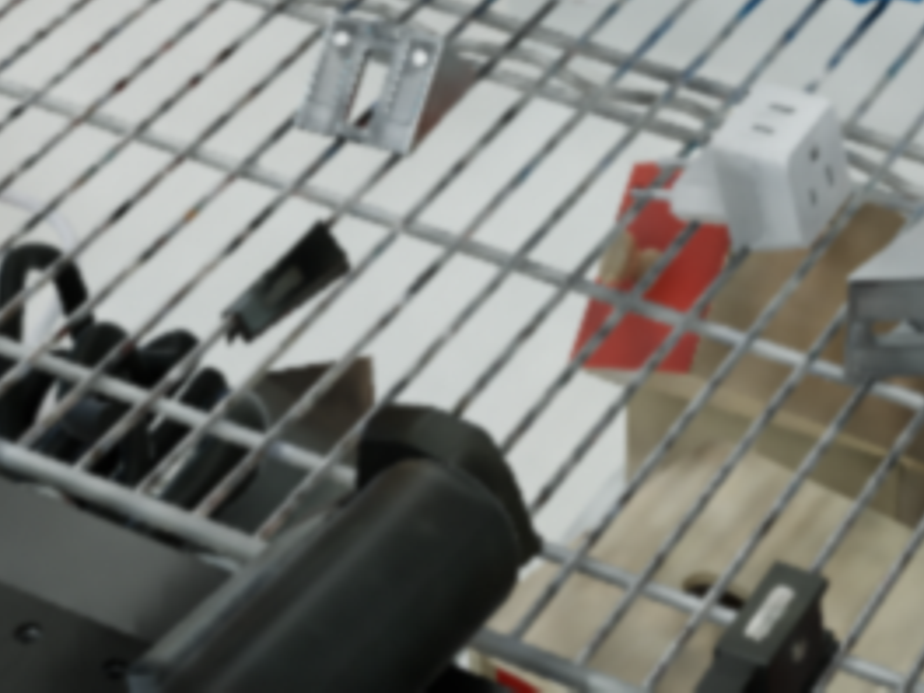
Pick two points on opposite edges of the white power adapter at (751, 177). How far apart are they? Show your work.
Actual span ≈ 4.5 cm
Edge pixels: (717, 131), (805, 248)
Span in the image = √((805 − 717)² + (248 − 131)²) = 146 px
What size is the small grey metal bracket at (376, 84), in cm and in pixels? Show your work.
Actual span ≈ 4.6 cm
Edge pixels: (315, 64), (451, 110)
Span in the image = √((451 − 315)² + (110 − 64)²) = 144 px
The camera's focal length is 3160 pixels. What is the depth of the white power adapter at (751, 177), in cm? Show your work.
Distance = focal length × actual span ÷ span in the image = 3160 × 4.5 ÷ 146 = 97.4 cm
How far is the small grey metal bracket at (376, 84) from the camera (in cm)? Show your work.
Distance = focal length × actual span ÷ span in the image = 3160 × 4.6 ÷ 144 = 100.9 cm
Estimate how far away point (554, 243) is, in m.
2.106
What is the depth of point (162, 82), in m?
2.237
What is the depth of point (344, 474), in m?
0.896
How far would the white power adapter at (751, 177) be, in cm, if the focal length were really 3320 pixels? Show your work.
Distance = focal length × actual span ÷ span in the image = 3320 × 4.5 ÷ 146 = 102.3 cm
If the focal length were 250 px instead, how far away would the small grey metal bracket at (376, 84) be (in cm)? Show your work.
Distance = focal length × actual span ÷ span in the image = 250 × 4.6 ÷ 144 = 8.0 cm
